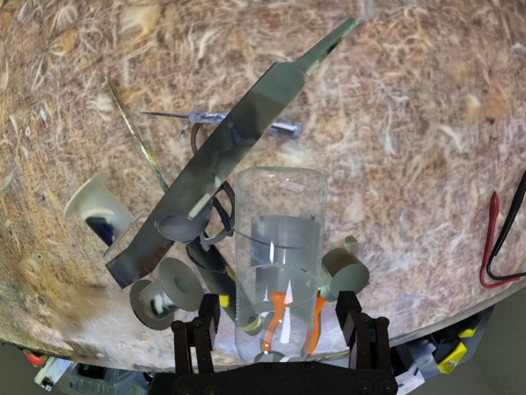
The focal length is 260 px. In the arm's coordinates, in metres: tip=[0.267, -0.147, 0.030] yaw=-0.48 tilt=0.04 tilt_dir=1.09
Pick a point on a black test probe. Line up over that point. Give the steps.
Black test probe: at (509, 219)
Where the gripper would land: (278, 294)
Offset right in the image ≈ 0.280 m
Offset up in the image ≈ 0.016 m
Image right, in the arm's axes = (cos(yaw), sin(yaw)) = (cos(-0.48), sin(-0.48)) = (0.887, -0.462)
Image up, in the arm's axes = (-sin(yaw), cos(yaw)) = (0.462, 0.887)
Move = offset right × image right + offset up × image up = 0.280 × (0.887, -0.462) + 0.016 × (0.462, 0.887) = (0.256, -0.115) m
Target = tip + move = (0.267, -0.147) + (0.256, -0.115) = (0.523, -0.262) m
Length of the move = √(0.256² + (-0.115)²) = 0.281 m
Lined up before moving (within 0.02 m)? 0.281 ≥ 0.02, so no
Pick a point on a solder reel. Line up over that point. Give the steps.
Solder reel: at (148, 295)
Where the gripper would land: (278, 294)
Offset right in the image ≈ -0.108 m
Offset up in the image ≈ -0.035 m
Image right, in the arm's axes = (cos(yaw), sin(yaw)) = (cos(-0.48), sin(-0.48)) = (0.887, -0.462)
Image up, in the arm's axes = (-sin(yaw), cos(yaw)) = (0.462, 0.887)
Move = offset right × image right + offset up × image up = -0.108 × (0.887, -0.462) + (-0.035) × (0.462, 0.887) = (-0.112, 0.019) m
Target = tip + move = (0.267, -0.147) + (-0.112, 0.019) = (0.155, -0.128) m
Length of the move = √((-0.112)² + 0.019²) = 0.114 m
Lined up before moving (within 0.02 m)? 0.114 ≥ 0.02, so no
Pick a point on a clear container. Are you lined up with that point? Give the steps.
Clear container: at (295, 215)
Where the gripper would land: (278, 294)
Offset right in the image ≈ 0.009 m
Offset up in the image ≈ 0.051 m
Image right, in the arm's axes = (cos(yaw), sin(yaw)) = (cos(-0.48), sin(-0.48)) = (0.887, -0.462)
Image up, in the arm's axes = (-sin(yaw), cos(yaw)) = (0.462, 0.887)
Move = offset right × image right + offset up × image up = 0.009 × (0.887, -0.462) + 0.051 × (0.462, 0.887) = (0.032, 0.041) m
Target = tip + move = (0.267, -0.147) + (0.032, 0.041) = (0.299, -0.106) m
Length of the move = √(0.032² + 0.041²) = 0.052 m
Lined up (within 0.02 m)? 0.052 ≥ 0.02, so no
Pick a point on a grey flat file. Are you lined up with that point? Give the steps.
Grey flat file: at (147, 247)
Where the gripper would land: (278, 294)
Offset right in the image ≈ -0.106 m
Offset up in the image ≈ 0.005 m
Image right, in the arm's axes = (cos(yaw), sin(yaw)) = (cos(-0.48), sin(-0.48)) = (0.887, -0.462)
Image up, in the arm's axes = (-sin(yaw), cos(yaw)) = (0.462, 0.887)
Move = offset right × image right + offset up × image up = -0.106 × (0.887, -0.462) + 0.005 × (0.462, 0.887) = (-0.092, 0.053) m
Target = tip + move = (0.267, -0.147) + (-0.092, 0.053) = (0.175, -0.094) m
Length of the move = √((-0.092)² + 0.053²) = 0.106 m
Lined up (within 0.02 m)? 0.106 ≥ 0.02, so no
